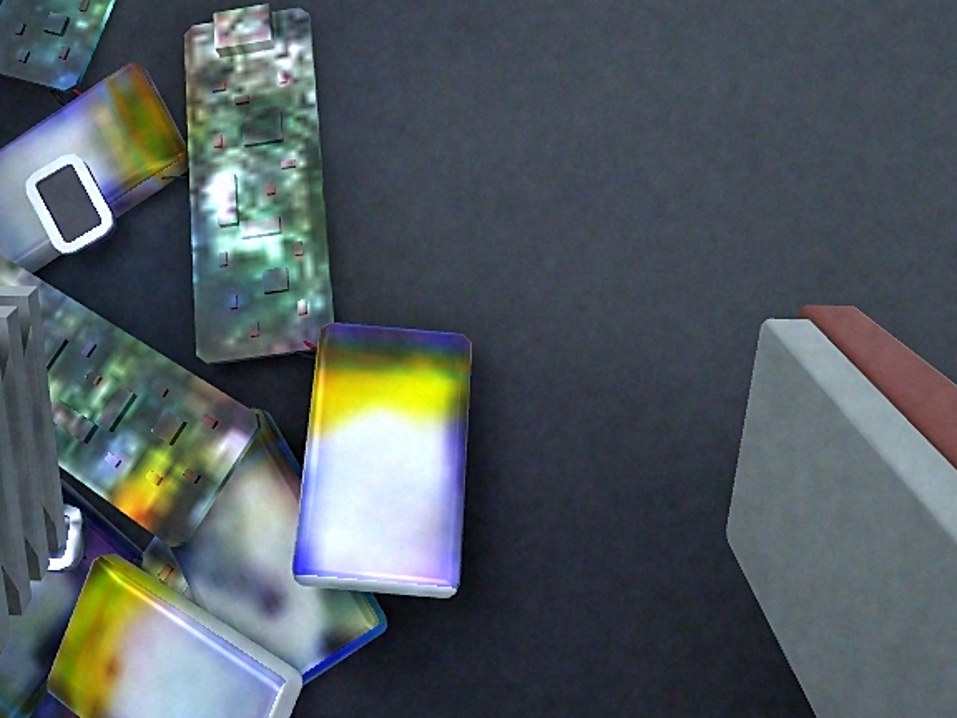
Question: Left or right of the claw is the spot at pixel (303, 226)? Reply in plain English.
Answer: The spot at pixel (303, 226) is positioned to the gripper's left.

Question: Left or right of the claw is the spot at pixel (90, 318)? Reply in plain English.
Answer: The spot at pixel (90, 318) is positioned to the gripper's left.

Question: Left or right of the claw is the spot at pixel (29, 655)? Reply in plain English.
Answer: The spot at pixel (29, 655) is positioned to the gripper's left.

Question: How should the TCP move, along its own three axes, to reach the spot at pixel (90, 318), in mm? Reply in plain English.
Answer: The TCP reaches the spot at pixel (90, 318) after a tool-frame translation of 41 millimeters to the left, 15 millimeters down and 59 millimeters forward.

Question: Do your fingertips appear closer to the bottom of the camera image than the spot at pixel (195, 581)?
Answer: No.

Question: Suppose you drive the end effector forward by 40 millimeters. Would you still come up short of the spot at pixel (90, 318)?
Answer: yes

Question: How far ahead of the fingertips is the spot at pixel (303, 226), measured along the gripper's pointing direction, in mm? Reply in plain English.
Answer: The forward distance from the fingertips along the gripper's axis to the spot at pixel (303, 226) is 66 millimeters.

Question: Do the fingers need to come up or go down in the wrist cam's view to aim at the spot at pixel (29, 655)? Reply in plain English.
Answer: Aiming the end effector at the spot at pixel (29, 655) requires, in the camera image, a move down.

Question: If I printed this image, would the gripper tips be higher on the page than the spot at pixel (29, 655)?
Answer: Yes.

